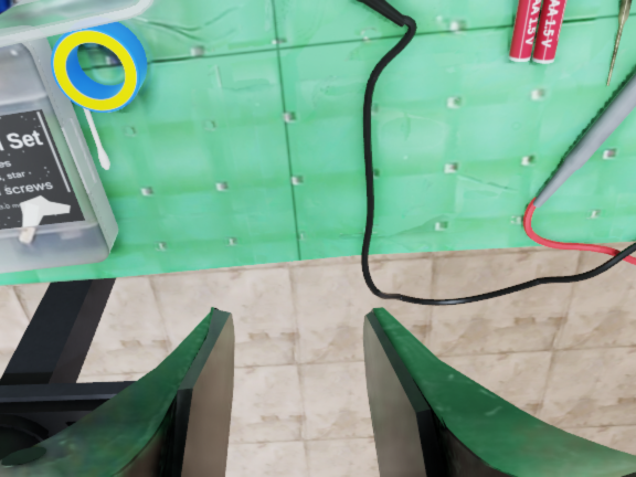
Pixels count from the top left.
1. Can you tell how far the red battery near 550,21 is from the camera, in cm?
approximately 27.7 cm
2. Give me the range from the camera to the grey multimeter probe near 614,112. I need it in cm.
approximately 30.4 cm
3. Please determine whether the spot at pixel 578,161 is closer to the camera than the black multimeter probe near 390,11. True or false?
false
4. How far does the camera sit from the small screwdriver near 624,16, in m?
approximately 0.282 m
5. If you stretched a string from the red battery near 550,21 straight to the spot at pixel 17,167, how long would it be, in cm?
approximately 26.6 cm
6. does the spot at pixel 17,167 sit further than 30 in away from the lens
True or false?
false
